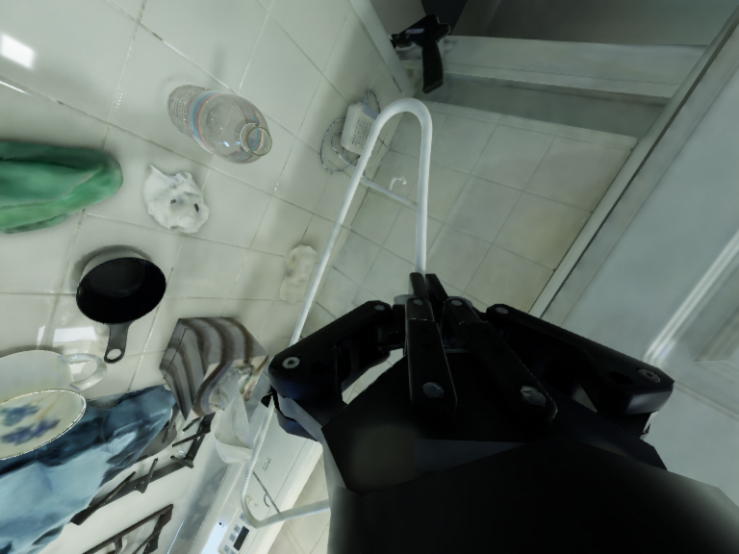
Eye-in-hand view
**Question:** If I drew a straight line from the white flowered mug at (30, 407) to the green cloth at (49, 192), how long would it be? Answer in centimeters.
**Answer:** 28.3 cm.

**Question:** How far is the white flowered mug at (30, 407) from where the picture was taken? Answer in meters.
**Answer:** 0.336 m.

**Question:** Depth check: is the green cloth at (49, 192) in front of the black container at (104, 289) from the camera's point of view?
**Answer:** Yes.

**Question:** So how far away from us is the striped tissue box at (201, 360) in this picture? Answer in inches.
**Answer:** 16.4 in.

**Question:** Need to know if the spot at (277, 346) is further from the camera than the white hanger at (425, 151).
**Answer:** Yes.

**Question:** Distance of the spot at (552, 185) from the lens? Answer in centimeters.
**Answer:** 47.4 cm.

